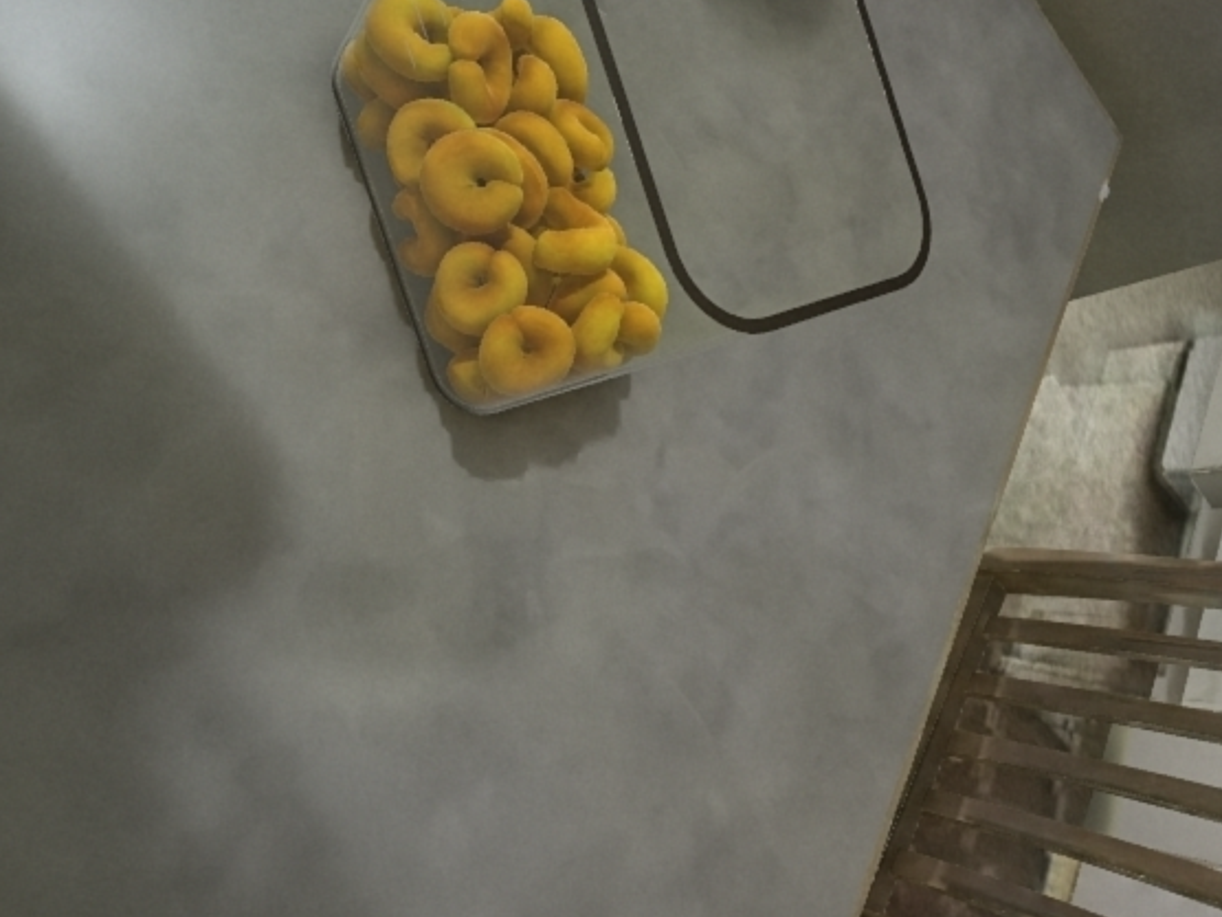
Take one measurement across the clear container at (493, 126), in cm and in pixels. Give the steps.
Physical span ≈ 17.2 cm
Edges: (365, 185), (872, 25)
Span in pixels = sqrt((872 - 365)^2 + (185 - 25)^2) = 532 px
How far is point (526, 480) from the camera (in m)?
0.340
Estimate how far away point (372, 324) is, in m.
0.315
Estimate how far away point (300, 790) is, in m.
0.278
